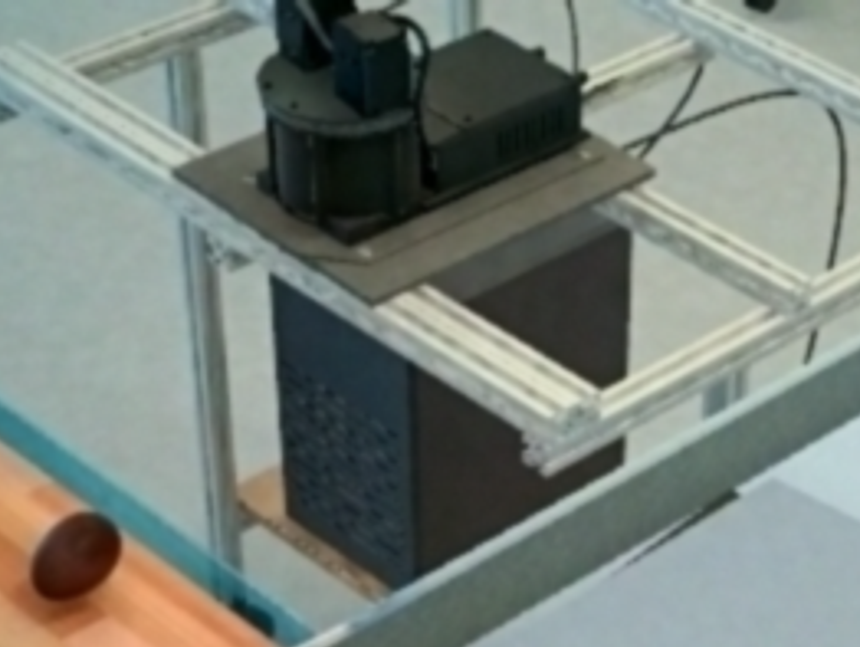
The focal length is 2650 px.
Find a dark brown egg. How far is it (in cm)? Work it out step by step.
Location: (77, 550)
Endpoints: (39, 594), (111, 522)
Size in pixels = sqrt((111 - 39)**2 + (594 - 522)**2) = 102 px
True size ~ 5.4 cm
Depth = focal length * true size / size in pixels = 2650 * 5.4 / 102 = 140.3 cm
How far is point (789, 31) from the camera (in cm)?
312.1
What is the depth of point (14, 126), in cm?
282.8
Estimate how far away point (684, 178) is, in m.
2.841
